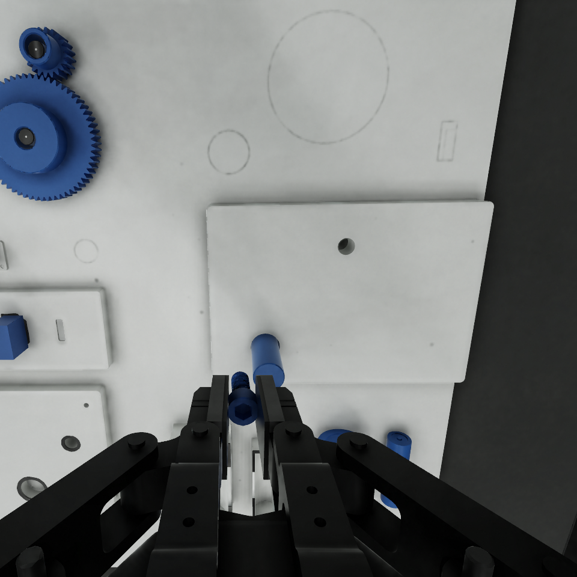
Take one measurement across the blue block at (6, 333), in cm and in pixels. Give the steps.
Actual size ≈ 2.8 cm
Opposite edges: (3, 315), (11, 359)
Size in pixels = √((11 - 3)² + (359 - 315)²) = 45 px
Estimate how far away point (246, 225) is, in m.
0.210
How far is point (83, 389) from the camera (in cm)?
24.9
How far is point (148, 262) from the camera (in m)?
0.232
